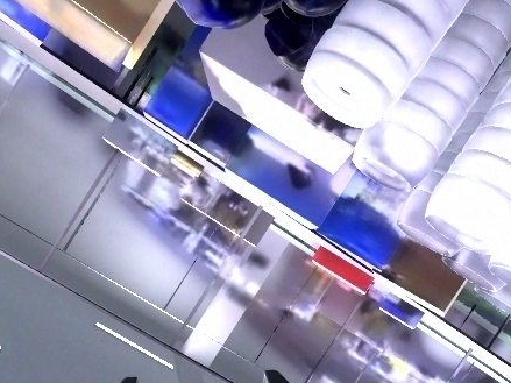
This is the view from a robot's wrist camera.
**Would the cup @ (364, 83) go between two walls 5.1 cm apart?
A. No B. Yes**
A.

